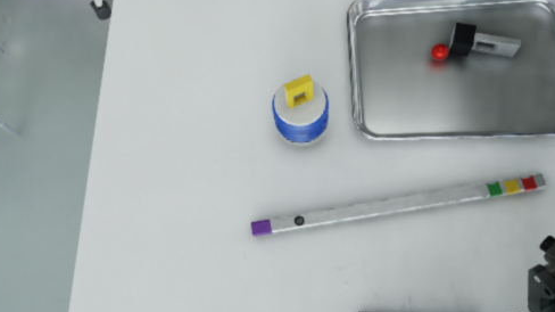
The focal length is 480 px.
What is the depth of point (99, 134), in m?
0.569
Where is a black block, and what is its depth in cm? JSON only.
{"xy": [458, 41], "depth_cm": 51.4}
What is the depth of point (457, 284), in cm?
45.2
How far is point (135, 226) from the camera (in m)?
0.522
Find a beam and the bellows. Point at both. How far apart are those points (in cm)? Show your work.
Beam: pixel (465, 190), depth ≈ 47.1 cm
Bellows: pixel (307, 106), depth ≈ 46.9 cm
Gap across the image ≈ 17.4 cm
Depth gap = 47.1 - 46.9 = 0.2 cm
Total distance = sqrt(gap across the image^2 + depth gap^2) = sqrt(17.4^2 + 0.2^2) = 17.4 cm
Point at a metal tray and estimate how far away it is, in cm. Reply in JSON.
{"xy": [428, 103], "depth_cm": 51.9}
